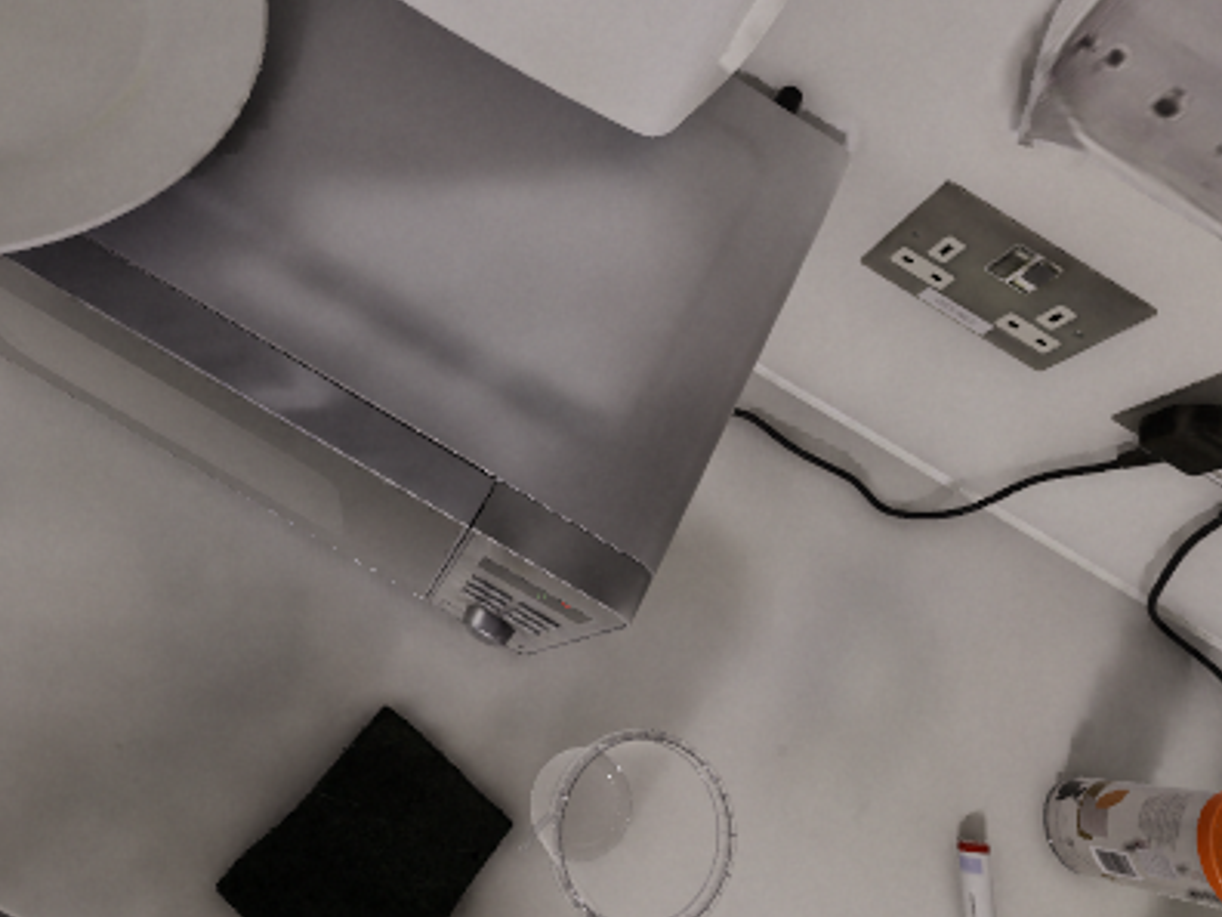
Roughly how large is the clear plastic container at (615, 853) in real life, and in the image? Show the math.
Actual size ~ 12.1 cm
Opposite edges: (568, 750), (709, 914)
Size in the image = sqrt((709 - 568)**2 + (914 - 750)**2) = 216 px
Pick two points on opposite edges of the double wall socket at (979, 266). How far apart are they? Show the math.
Actual size ~ 14.6 cm
Opposite edges: (902, 219), (1102, 342)
Size in the image = sqrt((1102 - 902)**2 + (342 - 219)**2) = 235 px
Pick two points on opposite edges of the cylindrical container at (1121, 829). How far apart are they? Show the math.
Actual size ~ 7.1 cm
Opposite edges: (1133, 888), (1144, 784)
Size in the image = sqrt((1144 - 1133)**2 + (888 - 784)**2) = 105 px
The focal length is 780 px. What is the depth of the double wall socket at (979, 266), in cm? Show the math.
Depth = focal length * actual size / size in the image = 780 * 14.6 / 235 = 48.5 cm
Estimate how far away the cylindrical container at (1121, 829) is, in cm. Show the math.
Depth = focal length * actual size / size in the image = 780 * 7.1 / 105 = 52.7 cm
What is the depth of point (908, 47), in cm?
38.9
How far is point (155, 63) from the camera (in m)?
0.323
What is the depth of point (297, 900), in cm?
46.6
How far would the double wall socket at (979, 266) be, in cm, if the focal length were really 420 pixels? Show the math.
Depth = focal length * actual size / size in the image = 420 * 14.6 / 235 = 26.1 cm
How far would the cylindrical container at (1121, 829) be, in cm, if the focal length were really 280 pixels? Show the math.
Depth = focal length * actual size / size in the image = 280 * 7.1 / 105 = 18.9 cm
